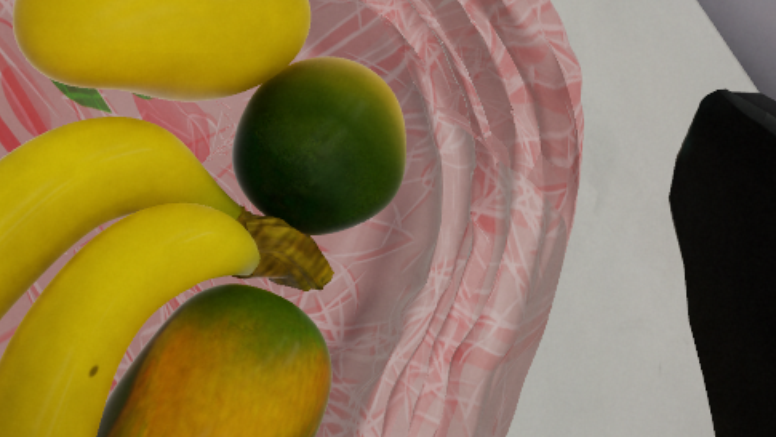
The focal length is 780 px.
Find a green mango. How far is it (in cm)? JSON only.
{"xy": [340, 140], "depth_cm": 31.1}
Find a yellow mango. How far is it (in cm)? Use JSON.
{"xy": [175, 4], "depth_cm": 28.5}
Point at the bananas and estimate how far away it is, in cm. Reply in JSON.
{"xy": [191, 237], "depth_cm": 26.9}
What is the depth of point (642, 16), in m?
0.64
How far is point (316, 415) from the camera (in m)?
0.28
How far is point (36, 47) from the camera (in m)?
0.28
